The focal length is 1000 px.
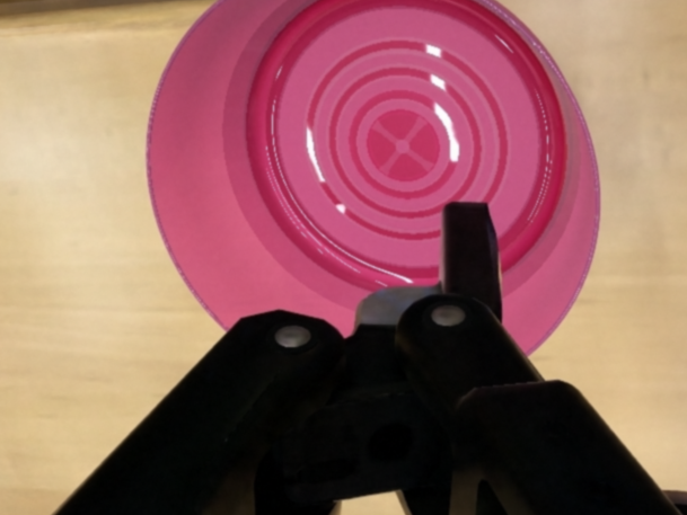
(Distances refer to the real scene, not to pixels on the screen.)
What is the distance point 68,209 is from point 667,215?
194 mm

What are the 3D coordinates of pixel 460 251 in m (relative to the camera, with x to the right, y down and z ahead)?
(0.017, -0.001, 0.142)

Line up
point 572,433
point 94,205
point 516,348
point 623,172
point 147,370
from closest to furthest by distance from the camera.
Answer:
point 572,433 → point 516,348 → point 623,172 → point 94,205 → point 147,370

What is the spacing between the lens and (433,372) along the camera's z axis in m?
0.108

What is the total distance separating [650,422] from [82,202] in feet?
0.648

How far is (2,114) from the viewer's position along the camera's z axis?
0.333 meters

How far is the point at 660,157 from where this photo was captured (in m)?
0.273

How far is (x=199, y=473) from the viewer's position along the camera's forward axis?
9.2 cm

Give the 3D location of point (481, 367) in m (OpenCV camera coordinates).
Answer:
(0.015, 0.012, 0.108)

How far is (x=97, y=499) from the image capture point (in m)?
0.088

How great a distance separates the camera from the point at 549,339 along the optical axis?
1.003ft

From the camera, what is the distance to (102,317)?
0.356 m

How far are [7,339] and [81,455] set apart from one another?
54 millimetres

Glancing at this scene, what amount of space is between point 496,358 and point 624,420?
0.707ft

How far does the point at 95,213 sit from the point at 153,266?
2.6cm

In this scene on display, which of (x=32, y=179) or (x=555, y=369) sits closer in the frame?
(x=555, y=369)

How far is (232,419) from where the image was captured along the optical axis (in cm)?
10.1

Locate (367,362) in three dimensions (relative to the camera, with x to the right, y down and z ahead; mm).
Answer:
(3, 13, 120)

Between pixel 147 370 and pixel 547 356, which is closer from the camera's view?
pixel 547 356

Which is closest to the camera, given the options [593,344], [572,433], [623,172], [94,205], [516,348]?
[572,433]

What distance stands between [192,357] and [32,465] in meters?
0.097

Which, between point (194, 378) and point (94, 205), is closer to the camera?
point (194, 378)

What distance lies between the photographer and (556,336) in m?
0.305
